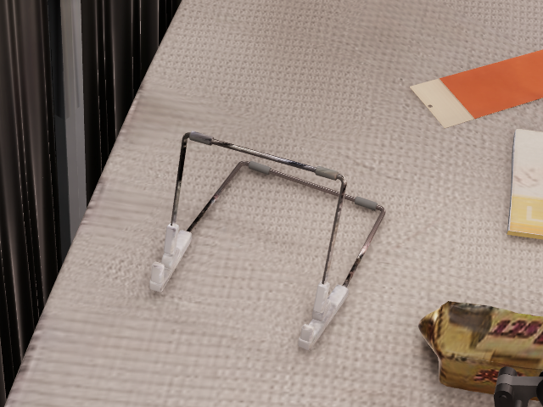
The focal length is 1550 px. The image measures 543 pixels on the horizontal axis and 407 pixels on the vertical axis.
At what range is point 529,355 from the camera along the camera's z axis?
125.0 centimetres

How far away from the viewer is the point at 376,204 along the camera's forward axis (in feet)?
4.657

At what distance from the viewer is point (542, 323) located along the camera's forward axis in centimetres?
127.5

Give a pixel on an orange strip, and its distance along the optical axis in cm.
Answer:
(465,96), 155.6 cm

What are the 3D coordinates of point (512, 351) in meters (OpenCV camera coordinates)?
(0.195, 0.120, 1.253)

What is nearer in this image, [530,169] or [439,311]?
[439,311]

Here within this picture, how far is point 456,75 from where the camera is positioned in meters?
1.579

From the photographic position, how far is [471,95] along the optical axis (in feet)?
5.109

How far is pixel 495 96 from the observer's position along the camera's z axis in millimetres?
1558

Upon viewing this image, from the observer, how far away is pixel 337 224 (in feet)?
4.144

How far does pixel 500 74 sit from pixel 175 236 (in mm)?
438

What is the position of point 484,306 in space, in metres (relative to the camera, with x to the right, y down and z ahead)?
(0.176, 0.086, 1.284)

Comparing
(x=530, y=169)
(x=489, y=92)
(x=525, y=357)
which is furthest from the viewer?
(x=489, y=92)

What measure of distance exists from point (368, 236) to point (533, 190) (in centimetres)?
17.2

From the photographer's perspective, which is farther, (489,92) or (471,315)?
(489,92)

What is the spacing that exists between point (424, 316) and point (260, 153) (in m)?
0.195

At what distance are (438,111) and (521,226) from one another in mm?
181

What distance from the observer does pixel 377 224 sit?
1.402m
